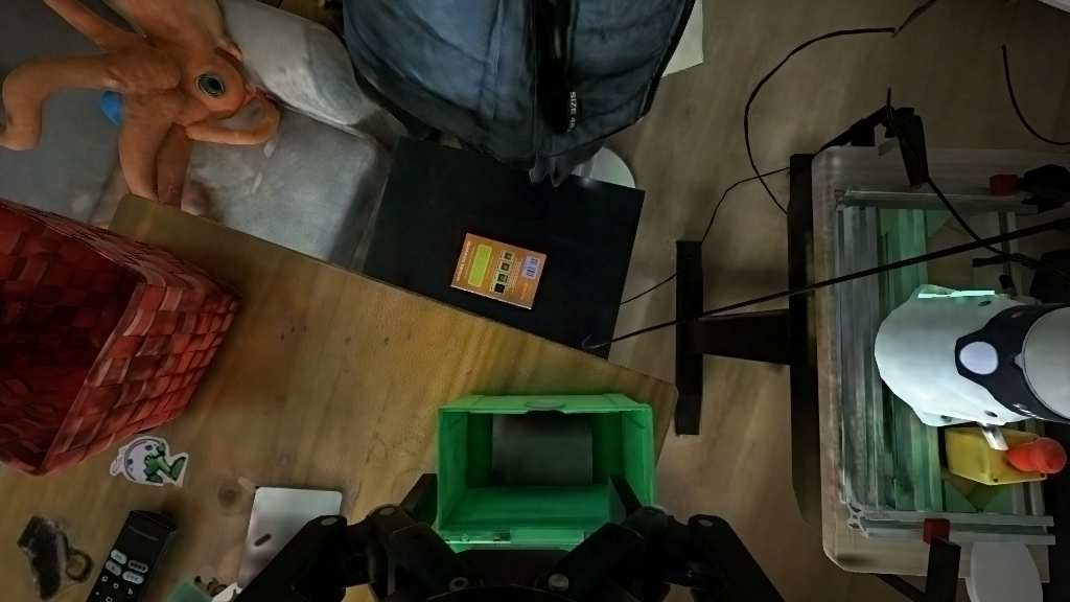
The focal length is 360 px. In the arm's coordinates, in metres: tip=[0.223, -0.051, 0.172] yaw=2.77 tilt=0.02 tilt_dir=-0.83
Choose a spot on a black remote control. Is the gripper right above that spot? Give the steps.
Black remote control: pixel (138, 571)
Going straight down, the gripper lands at: (529, 436)
Gap right in the image ≈ -0.296 m
Gap up in the image ≈ -0.100 m
Image right, in the arm's axes = (cos(yaw), sin(yaw)) = (cos(2.77), sin(2.77)) = (-0.932, 0.363)
Image up, in the arm's axes = (-sin(yaw), cos(yaw)) = (-0.363, -0.932)
Move = gap right · image right + gap up · image up = -0.296 · (-0.932, 0.363) + (-0.100) · (-0.363, -0.932) = (0.312, -0.014) m
New position = tip + move = (0.223, -0.051) + (0.312, -0.014) = (0.535, -0.065) m
Distance to move = √(0.312² + (-0.014)²) = 0.312 m
Lined up (within 0.02 m)? 0.312 ≥ 0.02, so no
